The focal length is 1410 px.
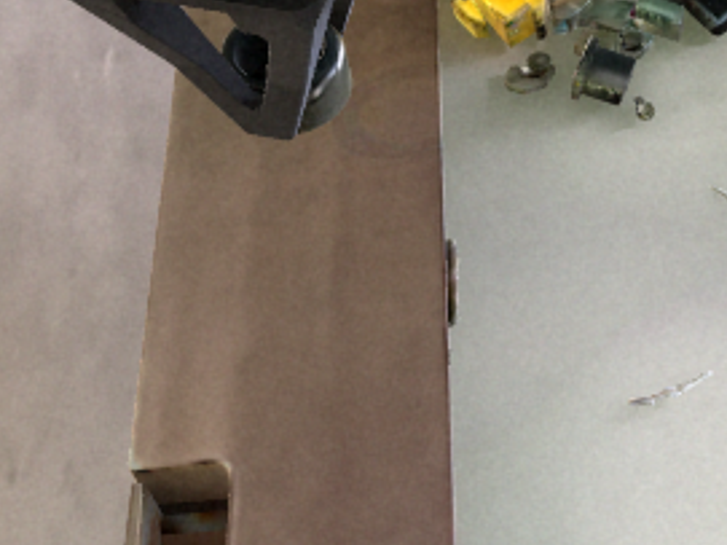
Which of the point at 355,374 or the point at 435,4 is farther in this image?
the point at 435,4

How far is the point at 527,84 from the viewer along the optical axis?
0.460 m

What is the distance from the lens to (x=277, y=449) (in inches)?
15.26

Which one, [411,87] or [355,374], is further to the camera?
[411,87]

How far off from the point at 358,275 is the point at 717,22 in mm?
150

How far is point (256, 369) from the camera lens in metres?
0.404

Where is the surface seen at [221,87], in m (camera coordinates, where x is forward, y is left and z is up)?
(0.378, 0.037, 0.048)

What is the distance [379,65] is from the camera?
1.538 ft

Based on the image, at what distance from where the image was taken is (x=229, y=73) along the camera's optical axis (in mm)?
380

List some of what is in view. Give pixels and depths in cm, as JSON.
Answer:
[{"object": "curved black rectangular cap", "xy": [722, 9], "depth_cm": 46.1}]

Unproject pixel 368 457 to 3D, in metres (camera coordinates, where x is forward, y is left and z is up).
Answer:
(0.382, -0.002, -0.050)

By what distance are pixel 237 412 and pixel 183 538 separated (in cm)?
4.1

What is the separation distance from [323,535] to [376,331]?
0.211 ft

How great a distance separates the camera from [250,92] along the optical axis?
0.386m

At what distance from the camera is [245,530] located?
0.375 meters

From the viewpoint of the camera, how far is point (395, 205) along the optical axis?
0.432 metres

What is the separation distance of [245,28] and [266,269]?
0.107 m
